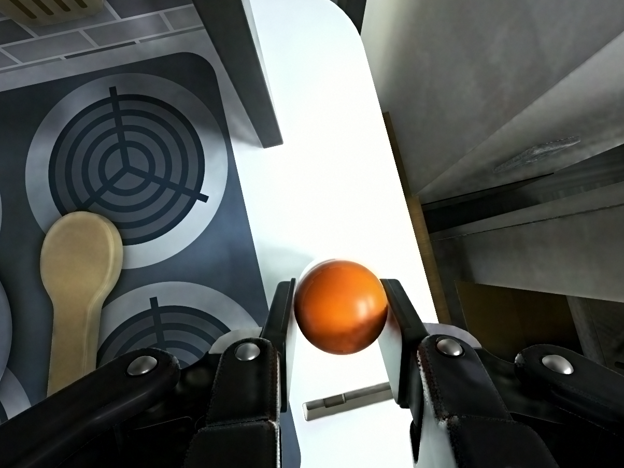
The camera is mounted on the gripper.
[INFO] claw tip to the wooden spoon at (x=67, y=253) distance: 6.0 inches
